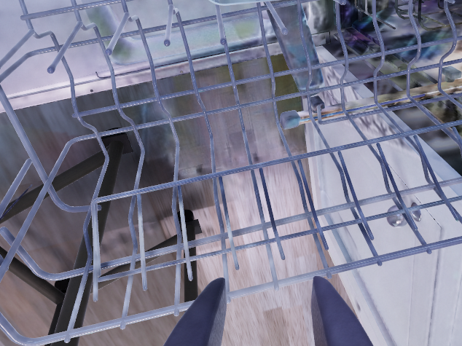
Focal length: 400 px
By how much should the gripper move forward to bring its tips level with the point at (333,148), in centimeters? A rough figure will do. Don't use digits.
seventeen centimetres
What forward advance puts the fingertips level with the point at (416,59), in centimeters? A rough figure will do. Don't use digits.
twenty-six centimetres
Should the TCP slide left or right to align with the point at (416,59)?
right
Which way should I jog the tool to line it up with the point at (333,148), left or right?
right
